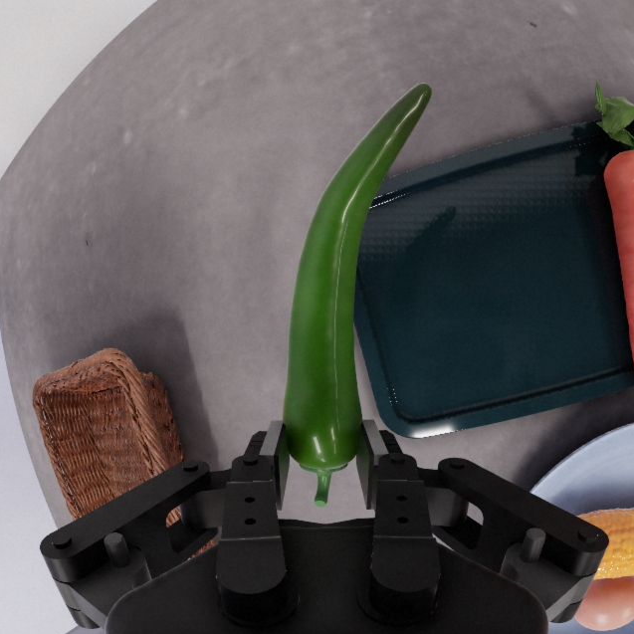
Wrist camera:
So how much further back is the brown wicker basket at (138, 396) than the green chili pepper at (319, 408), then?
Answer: 4.3 in
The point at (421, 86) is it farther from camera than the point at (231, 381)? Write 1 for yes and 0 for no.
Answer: 0
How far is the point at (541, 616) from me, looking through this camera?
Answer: 1.7 in
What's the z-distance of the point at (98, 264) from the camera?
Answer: 13.8 in
